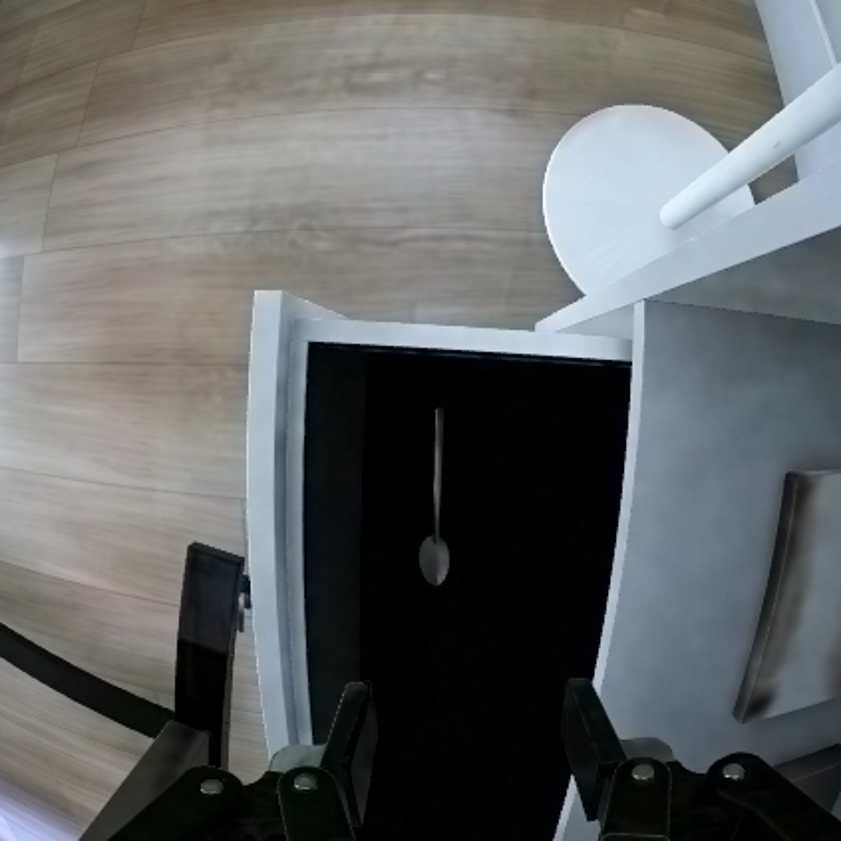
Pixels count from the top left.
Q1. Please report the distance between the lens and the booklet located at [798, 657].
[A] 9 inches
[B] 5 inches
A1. A

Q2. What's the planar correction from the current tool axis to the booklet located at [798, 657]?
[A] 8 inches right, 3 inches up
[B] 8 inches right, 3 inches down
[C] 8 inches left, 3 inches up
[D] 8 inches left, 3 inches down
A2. B

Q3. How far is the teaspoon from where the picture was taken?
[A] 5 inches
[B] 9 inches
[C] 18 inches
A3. C

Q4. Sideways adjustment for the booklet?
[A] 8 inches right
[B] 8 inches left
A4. A

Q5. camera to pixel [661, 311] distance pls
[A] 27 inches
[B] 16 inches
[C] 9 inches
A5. C

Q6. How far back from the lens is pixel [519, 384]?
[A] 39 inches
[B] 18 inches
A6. B

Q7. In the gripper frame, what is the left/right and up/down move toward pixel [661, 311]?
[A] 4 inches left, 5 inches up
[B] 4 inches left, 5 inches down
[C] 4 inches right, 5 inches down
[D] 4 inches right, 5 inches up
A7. D

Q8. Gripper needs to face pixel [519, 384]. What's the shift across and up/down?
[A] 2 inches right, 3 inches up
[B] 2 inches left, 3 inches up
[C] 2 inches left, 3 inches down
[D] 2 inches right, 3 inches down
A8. A

